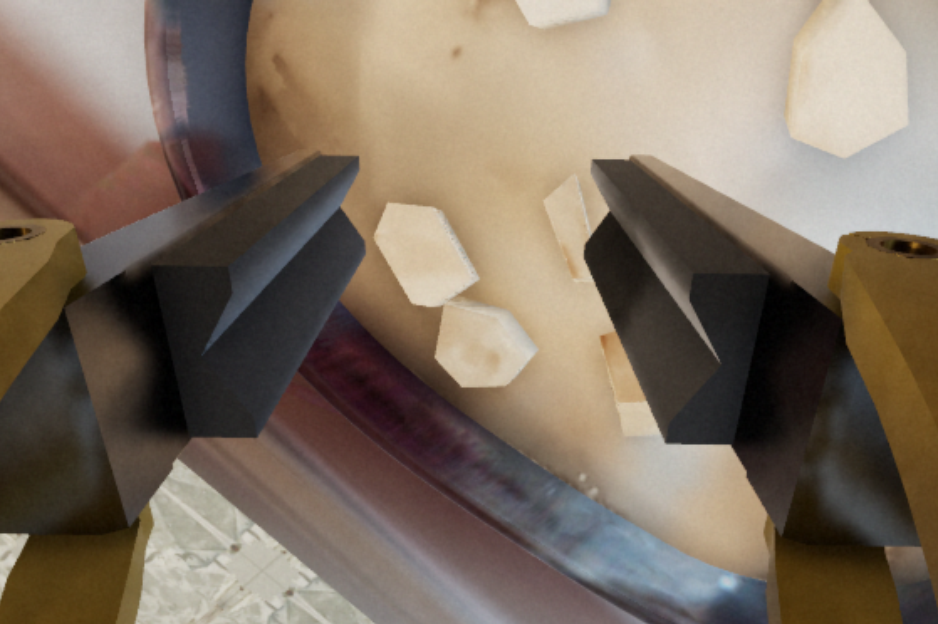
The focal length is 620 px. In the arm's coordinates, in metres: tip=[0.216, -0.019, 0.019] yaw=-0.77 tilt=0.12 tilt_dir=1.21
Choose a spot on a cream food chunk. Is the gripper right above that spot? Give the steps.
Cream food chunk: pixel (447, 269)
Going straight down, the gripper lands at: (494, 172)
Offset right in the picture ≈ -0.016 m
Offset up in the picture ≈ -0.032 m
Picture right, in the arm's axes = (cos(yaw), sin(yaw)) = (cos(-0.77), sin(-0.77)) = (0.718, -0.696)
Picture up, in the arm's axes = (-sin(yaw), cos(yaw)) = (0.696, 0.718)
Move = offset right * picture right + offset up * picture up = -0.016 * (0.718, -0.696) + (-0.032) * (0.696, 0.718) = (-0.034, -0.012) m
Target = tip + move = (0.216, -0.019) + (-0.034, -0.012) = (0.182, -0.031) m
Length of the move = sqrt((-0.034)^2 + (-0.012)^2) = 0.036 m
Lined up (within 0.02 m)? 0.036 >= 0.02, so no
